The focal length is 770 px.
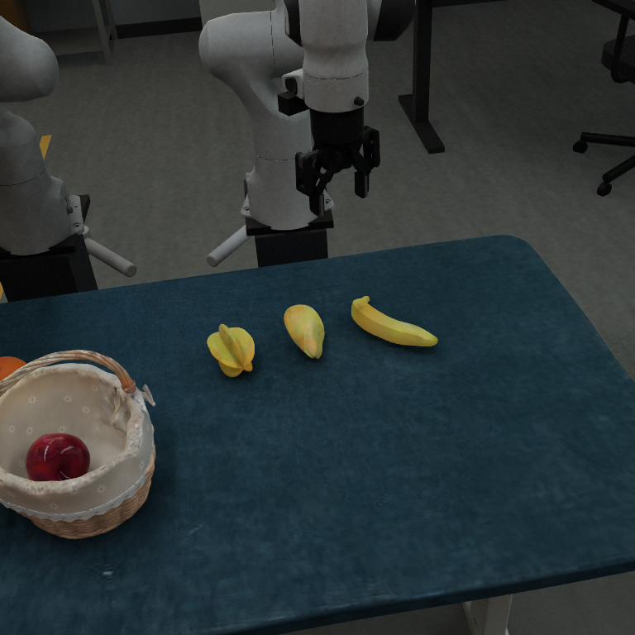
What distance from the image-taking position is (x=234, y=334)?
3.905 feet

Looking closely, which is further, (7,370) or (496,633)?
(496,633)

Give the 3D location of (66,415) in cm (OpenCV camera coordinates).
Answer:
(-34.5, 13.5, 106.3)

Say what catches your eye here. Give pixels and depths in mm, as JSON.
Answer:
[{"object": "long yellow fruit", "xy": [366, 322], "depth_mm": 1224}, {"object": "ribbed yellow fruit", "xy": [231, 345], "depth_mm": 1153}]

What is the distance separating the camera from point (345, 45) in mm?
981

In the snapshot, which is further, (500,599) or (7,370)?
(500,599)

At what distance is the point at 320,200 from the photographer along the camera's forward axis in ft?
3.683

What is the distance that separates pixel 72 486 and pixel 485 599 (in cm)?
91.8

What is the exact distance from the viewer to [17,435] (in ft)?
3.350

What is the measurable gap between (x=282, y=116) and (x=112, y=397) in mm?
611

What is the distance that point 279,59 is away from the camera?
1305mm

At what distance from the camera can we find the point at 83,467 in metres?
0.982

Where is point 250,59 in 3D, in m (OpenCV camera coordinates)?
(-0.112, -0.434, 1.303)

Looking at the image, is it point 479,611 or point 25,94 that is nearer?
point 25,94

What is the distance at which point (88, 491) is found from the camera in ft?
2.884

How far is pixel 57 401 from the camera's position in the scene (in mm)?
1050

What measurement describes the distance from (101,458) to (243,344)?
0.266 metres

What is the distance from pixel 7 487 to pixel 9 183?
0.707 m
